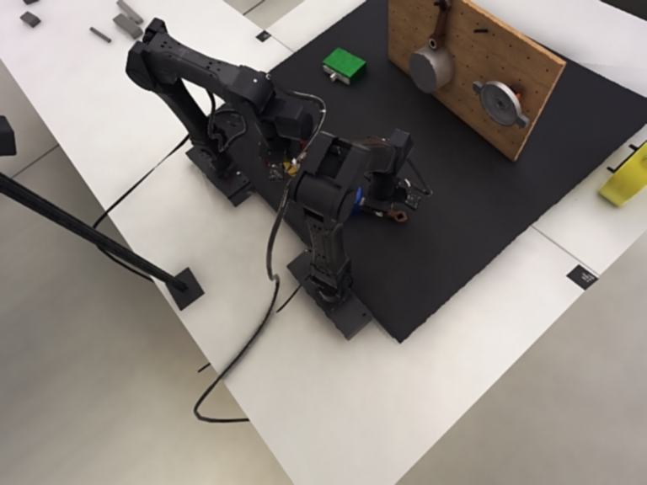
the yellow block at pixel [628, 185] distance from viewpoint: 883 millimeters.
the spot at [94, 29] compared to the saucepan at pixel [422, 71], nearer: The saucepan at pixel [422, 71].
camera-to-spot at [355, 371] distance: 918 millimeters.
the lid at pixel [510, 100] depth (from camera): 863 millimeters.
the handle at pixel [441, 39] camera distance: 977 millimeters.
